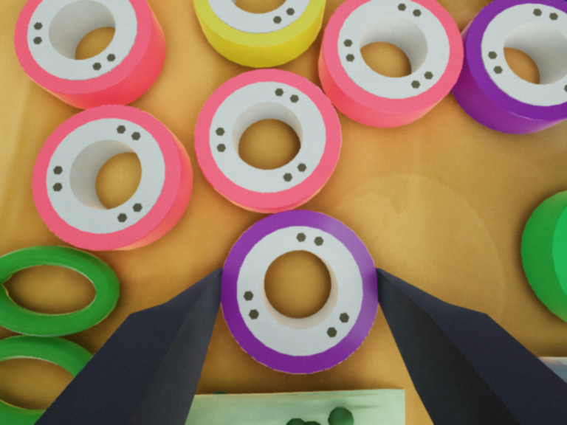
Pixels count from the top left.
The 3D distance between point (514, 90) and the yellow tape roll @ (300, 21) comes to 8.2 cm.
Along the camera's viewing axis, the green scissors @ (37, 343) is 8.4 cm out.
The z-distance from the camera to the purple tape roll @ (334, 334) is 8.1 cm.
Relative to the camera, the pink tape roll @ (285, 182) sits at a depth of 8.7 cm.
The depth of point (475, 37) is 9.4 cm.
